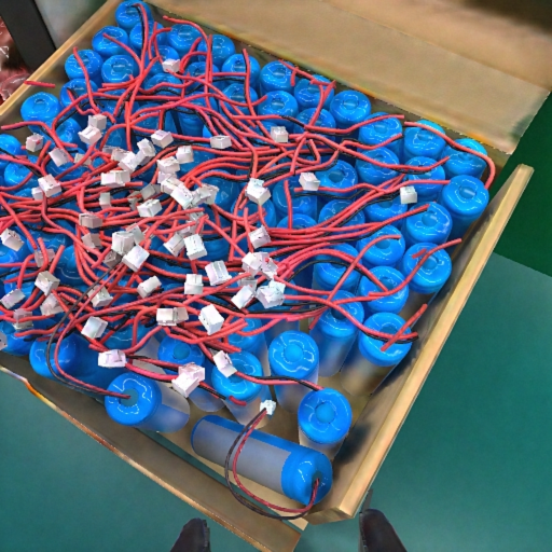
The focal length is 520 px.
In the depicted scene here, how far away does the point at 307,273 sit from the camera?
21.7cm

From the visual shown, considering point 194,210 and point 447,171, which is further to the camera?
point 447,171

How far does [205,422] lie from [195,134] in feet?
0.417

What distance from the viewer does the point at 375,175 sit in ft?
0.693

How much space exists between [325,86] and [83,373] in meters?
0.157

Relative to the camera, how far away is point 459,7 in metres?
0.363

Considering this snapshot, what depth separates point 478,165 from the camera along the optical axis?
0.692 feet

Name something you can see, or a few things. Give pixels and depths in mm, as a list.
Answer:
- blue battery [245,446]: 198 mm

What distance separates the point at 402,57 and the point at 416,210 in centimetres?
13.5

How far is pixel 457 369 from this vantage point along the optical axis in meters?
0.245

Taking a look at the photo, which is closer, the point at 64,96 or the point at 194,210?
the point at 194,210

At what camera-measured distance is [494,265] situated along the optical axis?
10.50 inches

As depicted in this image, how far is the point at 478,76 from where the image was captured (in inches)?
12.11

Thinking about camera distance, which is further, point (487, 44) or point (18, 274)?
point (487, 44)

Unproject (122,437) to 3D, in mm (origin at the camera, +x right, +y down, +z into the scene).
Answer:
(-58, 61, 198)

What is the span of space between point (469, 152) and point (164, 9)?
0.545 ft

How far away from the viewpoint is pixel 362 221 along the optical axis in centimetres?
20.4

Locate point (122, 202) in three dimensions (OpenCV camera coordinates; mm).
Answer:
(-60, -29, 204)
